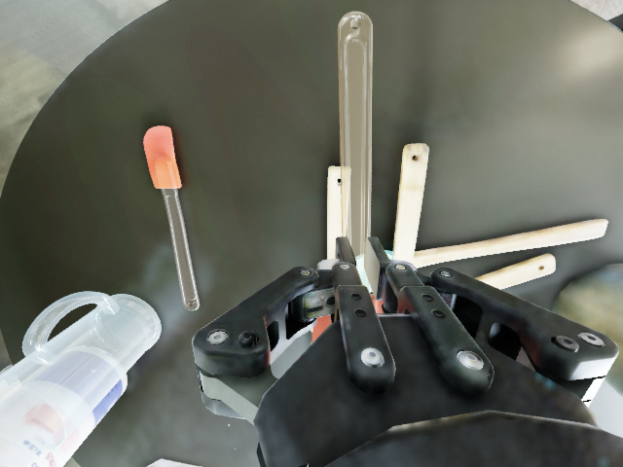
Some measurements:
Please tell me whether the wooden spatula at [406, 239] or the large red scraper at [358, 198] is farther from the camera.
the wooden spatula
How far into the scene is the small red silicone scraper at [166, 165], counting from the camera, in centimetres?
approximately 31.4 centimetres
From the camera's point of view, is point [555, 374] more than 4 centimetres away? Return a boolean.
true
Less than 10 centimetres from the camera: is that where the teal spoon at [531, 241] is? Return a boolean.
false
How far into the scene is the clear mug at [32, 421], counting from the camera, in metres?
approximately 0.297 metres
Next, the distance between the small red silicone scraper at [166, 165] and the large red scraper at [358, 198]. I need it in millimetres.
approximately 249 millimetres
